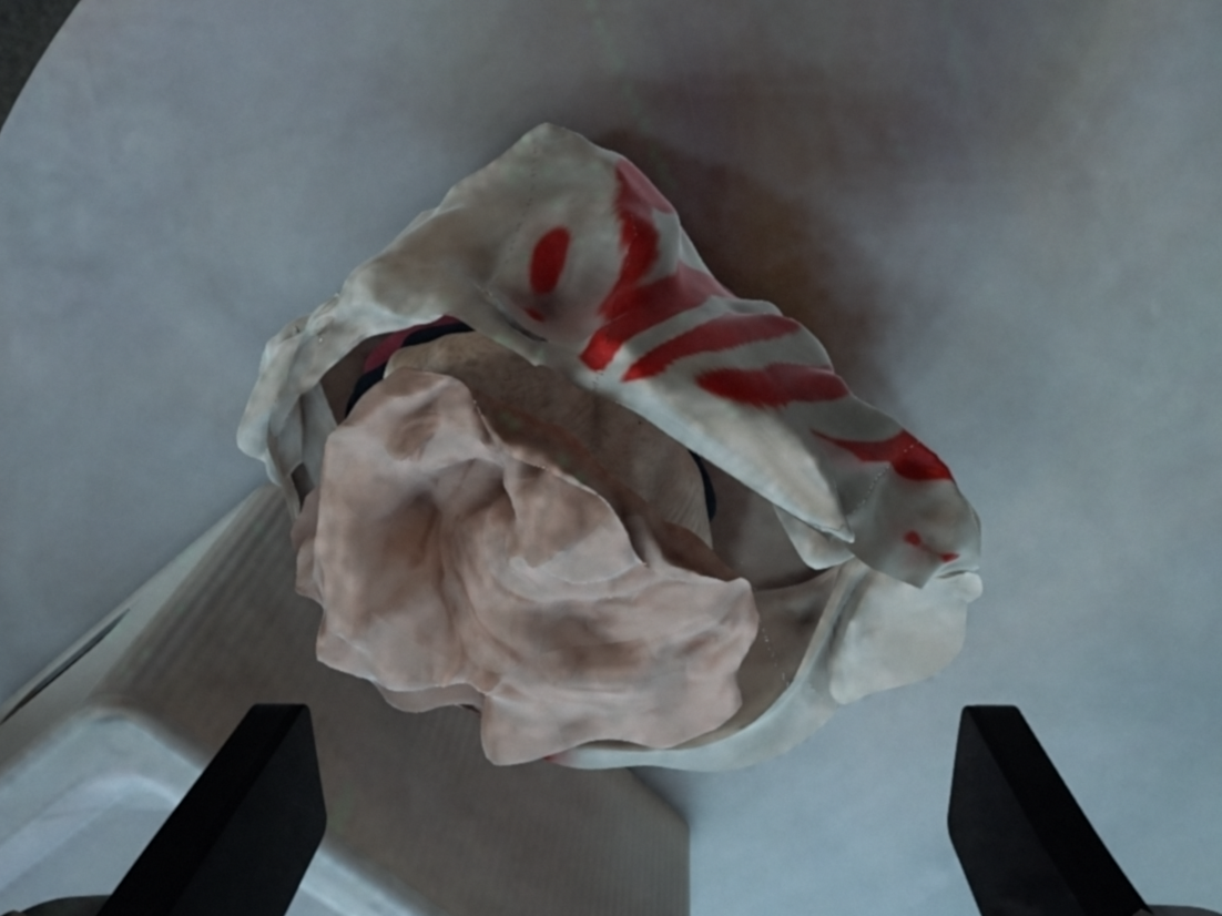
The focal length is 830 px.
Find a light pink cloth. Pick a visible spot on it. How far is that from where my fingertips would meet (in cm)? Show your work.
Where the fingertips would meet: at (638, 701), depth ≈ 12.4 cm
Light pink cloth: at (420, 565), depth ≈ 31.8 cm
Forward = object depth - fingertip depth = 31.8 - 12.4 = 19.4 cm
Right of the fingertips ≈ -9.1 cm
Down from the fingertips ≈ 1.1 cm
Total distance = √(forward² + right² + down²) = √(19.4² + (-9.1)² + 1.1²) = 21.5 cm
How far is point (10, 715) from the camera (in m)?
0.45
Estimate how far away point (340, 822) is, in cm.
34.9
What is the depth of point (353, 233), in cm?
40.0
